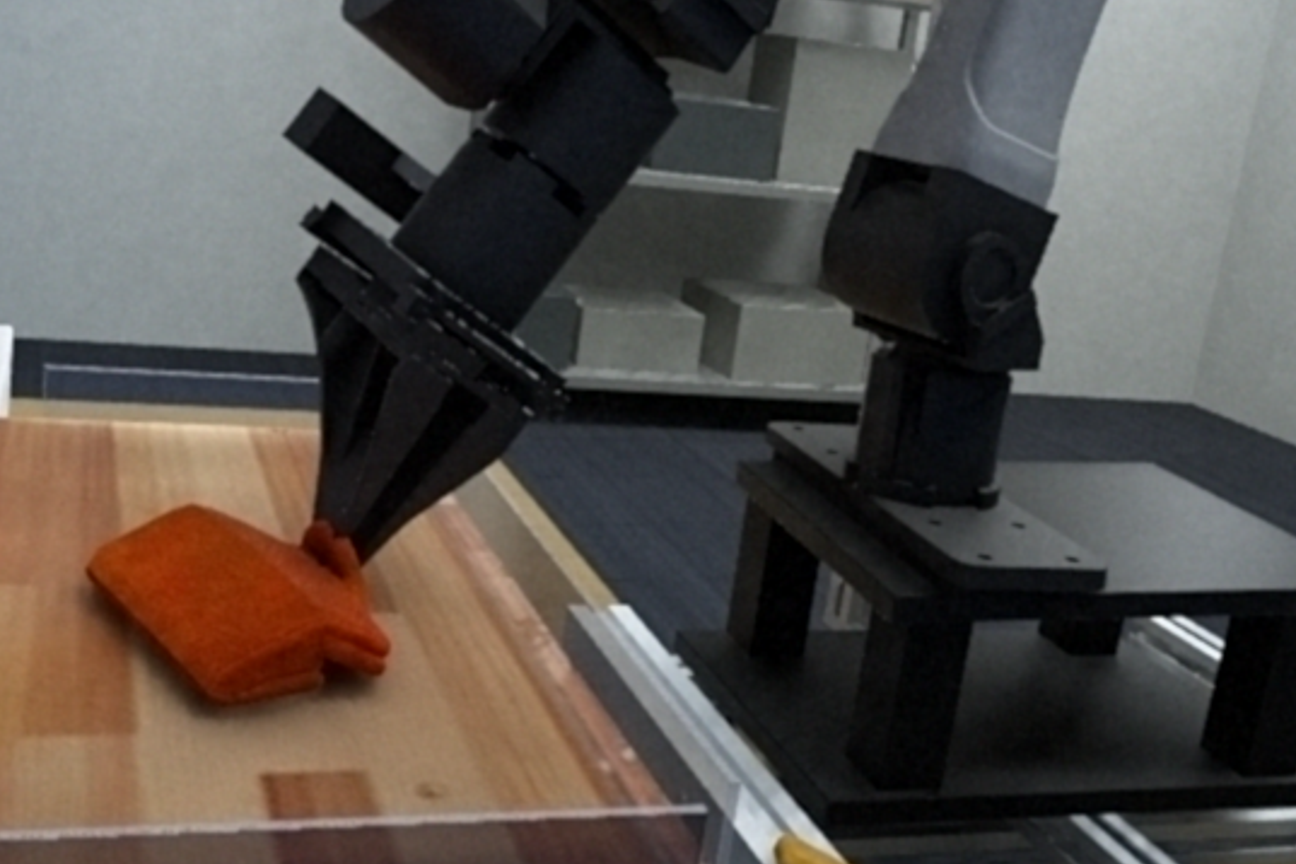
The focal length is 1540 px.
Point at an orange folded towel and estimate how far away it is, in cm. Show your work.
Position in the image: (187, 590)
Endpoints: (135, 624), (361, 571)
Size in pixels = sqrt((361 - 135)^2 + (624 - 571)^2) = 232 px
Actual size ≈ 7.6 cm
Depth = focal length * actual size / size in pixels = 1540 * 7.6 / 232 = 50.4 cm
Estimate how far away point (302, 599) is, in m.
0.48
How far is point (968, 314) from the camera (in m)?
0.63
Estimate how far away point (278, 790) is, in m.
0.42
